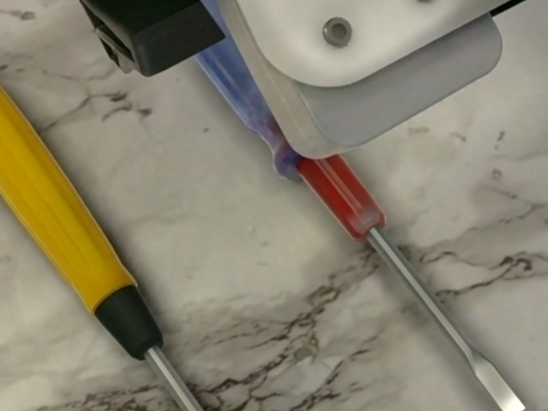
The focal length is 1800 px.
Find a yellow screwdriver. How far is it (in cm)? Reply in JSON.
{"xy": [96, 267], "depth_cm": 53.5}
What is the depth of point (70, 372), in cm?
53.8
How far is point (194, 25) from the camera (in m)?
0.39
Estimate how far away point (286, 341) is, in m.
0.54
